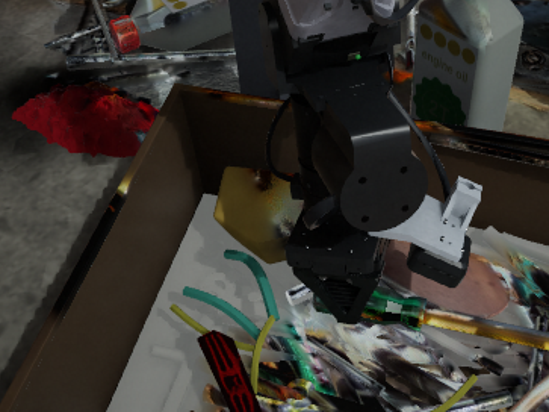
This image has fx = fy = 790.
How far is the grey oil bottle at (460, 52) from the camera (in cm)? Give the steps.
True span ≈ 9.5 cm
Edge pixels: (416, 45), (515, 61)
Apparent span = √((515 − 416)² + (61 − 45)²) = 100 px
Distance from the camera = focal length × true span ÷ apparent span = 790 × 9.5 ÷ 100 = 75.0 cm
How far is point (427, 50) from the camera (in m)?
0.747
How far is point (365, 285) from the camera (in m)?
0.580
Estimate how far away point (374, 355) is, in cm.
65.1
